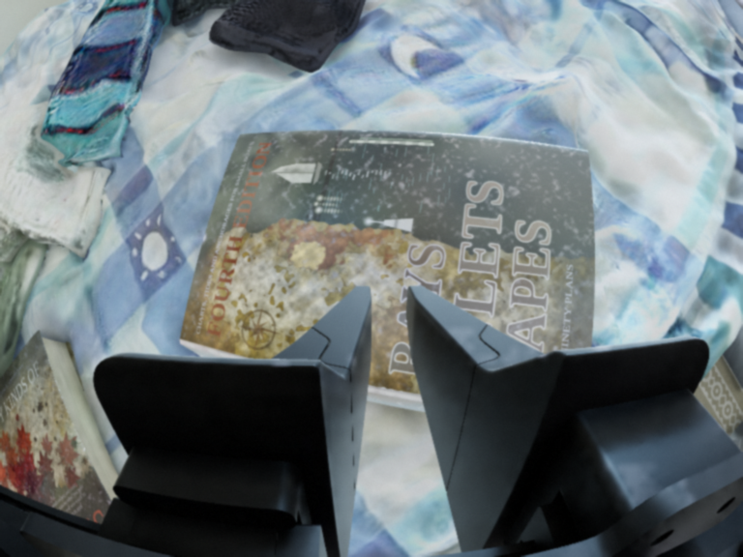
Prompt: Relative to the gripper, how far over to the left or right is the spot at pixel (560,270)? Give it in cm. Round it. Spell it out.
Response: ten centimetres right

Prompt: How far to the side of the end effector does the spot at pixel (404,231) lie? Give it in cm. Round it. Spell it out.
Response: two centimetres right

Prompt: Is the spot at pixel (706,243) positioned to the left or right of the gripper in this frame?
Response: right

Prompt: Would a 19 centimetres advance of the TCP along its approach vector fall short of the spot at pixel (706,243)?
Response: no

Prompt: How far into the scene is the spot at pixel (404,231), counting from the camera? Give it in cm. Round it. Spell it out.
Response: twenty-one centimetres

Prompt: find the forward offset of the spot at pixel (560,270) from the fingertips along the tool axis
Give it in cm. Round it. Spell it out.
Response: seven centimetres

